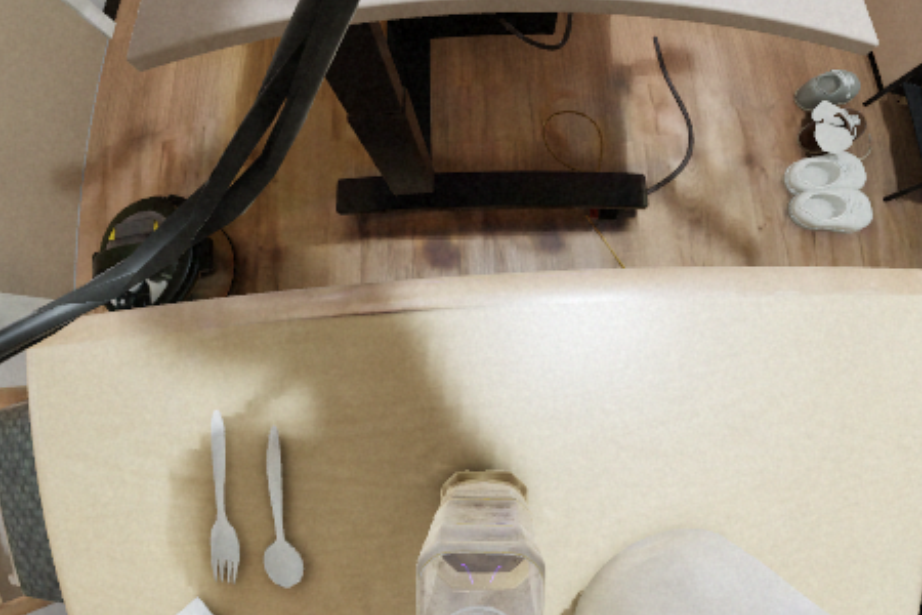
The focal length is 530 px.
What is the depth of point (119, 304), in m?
0.885
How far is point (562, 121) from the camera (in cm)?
113.8
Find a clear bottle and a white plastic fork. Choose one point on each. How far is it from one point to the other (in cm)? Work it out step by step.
Clear bottle: at (466, 548), depth ≈ 22.2 cm
White plastic fork: at (222, 550), depth ≈ 38.1 cm
Difference across the image ≈ 22.5 cm
Depth difference = 38.1 − 22.2 = 15.9 cm
Straight-line distance = √(difference across the image² + depth difference²) = √(22.5² + 15.9²) = 27.6 cm
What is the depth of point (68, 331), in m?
0.383
